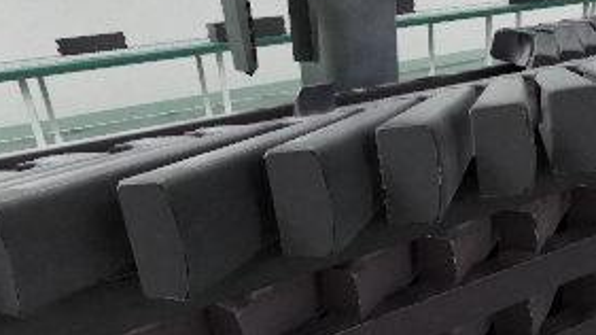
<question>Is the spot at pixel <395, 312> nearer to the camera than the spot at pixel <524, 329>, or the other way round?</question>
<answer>The spot at pixel <395, 312>.</answer>
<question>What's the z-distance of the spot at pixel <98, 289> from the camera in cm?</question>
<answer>10.9 centimetres.</answer>
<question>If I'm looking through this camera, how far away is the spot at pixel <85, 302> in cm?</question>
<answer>10.9 centimetres.</answer>
